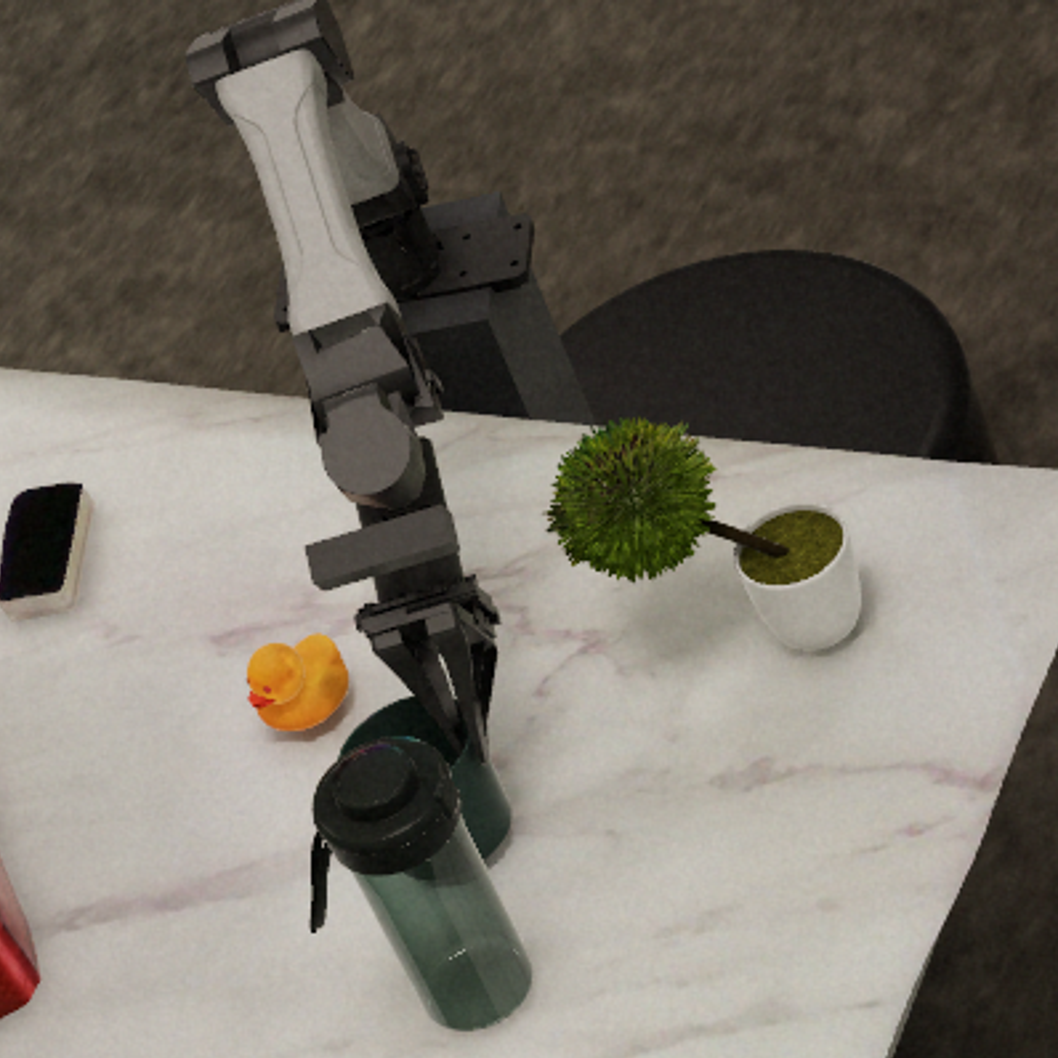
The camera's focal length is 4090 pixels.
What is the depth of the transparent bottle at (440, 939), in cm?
253.0
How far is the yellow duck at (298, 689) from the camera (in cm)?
282.4
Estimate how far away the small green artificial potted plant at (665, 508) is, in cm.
264.6
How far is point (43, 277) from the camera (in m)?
4.450
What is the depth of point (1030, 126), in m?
4.050
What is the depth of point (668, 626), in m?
2.738
